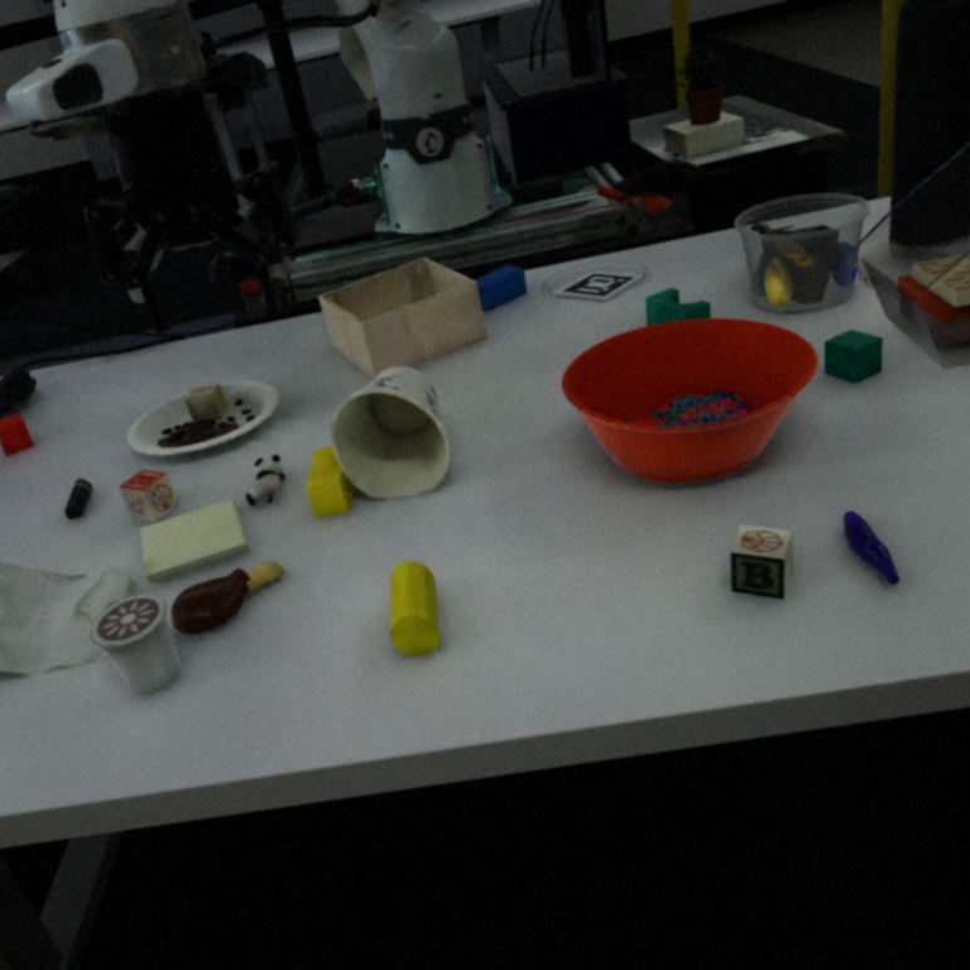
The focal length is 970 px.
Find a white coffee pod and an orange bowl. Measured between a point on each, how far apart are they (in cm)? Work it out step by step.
White coffee pod: pixel (130, 622), depth ≈ 59.7 cm
Orange bowl: pixel (729, 350), depth ≈ 75.0 cm
Gap in the image plane ≈ 46.1 cm
Depth gap = 75.0 − 59.7 = 15.3 cm
Total distance = √(gap in the image plane² + depth gap²) = √(46.1² + 15.3²) = 48.6 cm
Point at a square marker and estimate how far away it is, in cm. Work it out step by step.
Pixel: (608, 279)
Edge pixels: (541, 289), (651, 275)
Size in the image = √((651 − 541)² + (289 − 275)²) = 111 px
True size ≈ 11.8 cm
Distance = focal length × true size ÷ size in the image = 970 × 11.8 ÷ 111 = 103.1 cm
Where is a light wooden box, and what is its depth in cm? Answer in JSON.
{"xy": [406, 318], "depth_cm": 95.3}
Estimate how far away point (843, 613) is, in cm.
54.1
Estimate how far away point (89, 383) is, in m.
1.144
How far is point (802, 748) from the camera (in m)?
1.359
